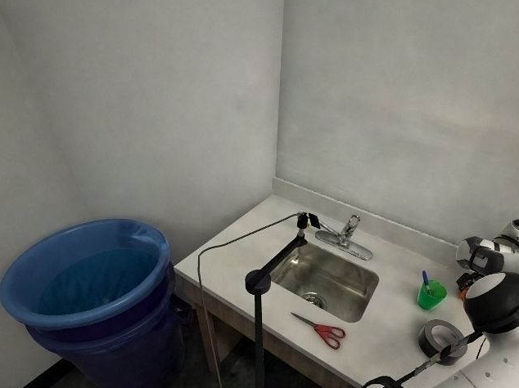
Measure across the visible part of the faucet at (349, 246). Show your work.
Physical size ~ 25.2 cm
Edge pixels: (316, 232), (372, 257)
Size in the image = sqrt((372 - 316)**2 + (257 - 232)**2) = 61 px
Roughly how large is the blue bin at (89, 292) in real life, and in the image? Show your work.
Physical size ~ 82.9 cm
Edge pixels: (37, 242), (184, 350)
Size in the image = sqrt((184 - 37)**2 + (350 - 242)**2) = 182 px
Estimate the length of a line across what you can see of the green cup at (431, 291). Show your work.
Physical size ~ 9.9 cm
Edge pixels: (418, 305), (439, 284)
Size in the image = sqrt((439 - 418)**2 + (305 - 284)**2) = 30 px
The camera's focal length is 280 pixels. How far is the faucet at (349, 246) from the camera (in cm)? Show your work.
Distance = focal length * physical size / size in the image = 280 * 25.2 / 61 = 115.7 cm
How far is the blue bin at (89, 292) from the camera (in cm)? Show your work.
Distance = focal length * physical size / size in the image = 280 * 82.9 / 182 = 127.5 cm
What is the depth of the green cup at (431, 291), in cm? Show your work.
Distance = focal length * physical size / size in the image = 280 * 9.9 / 30 = 92.4 cm
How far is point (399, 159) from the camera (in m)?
0.997
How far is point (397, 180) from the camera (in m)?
1.040
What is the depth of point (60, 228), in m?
1.171
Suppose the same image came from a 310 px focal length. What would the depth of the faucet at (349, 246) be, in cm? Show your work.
Distance = focal length * physical size / size in the image = 310 * 25.2 / 61 = 128.1 cm
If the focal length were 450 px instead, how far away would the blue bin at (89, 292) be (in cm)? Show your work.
Distance = focal length * physical size / size in the image = 450 * 82.9 / 182 = 205.0 cm
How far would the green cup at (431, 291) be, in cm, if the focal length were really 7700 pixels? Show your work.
Distance = focal length * physical size / size in the image = 7700 * 9.9 / 30 = 2541.0 cm
